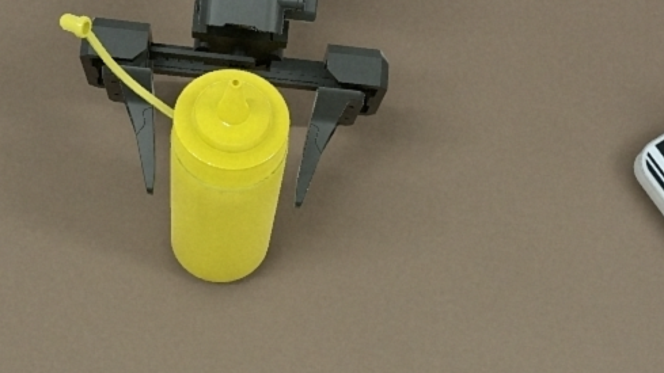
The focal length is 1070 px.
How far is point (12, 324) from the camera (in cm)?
67.6
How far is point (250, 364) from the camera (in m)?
0.691
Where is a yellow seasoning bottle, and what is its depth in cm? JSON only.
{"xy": [213, 220], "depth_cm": 61.6}
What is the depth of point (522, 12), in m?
0.849
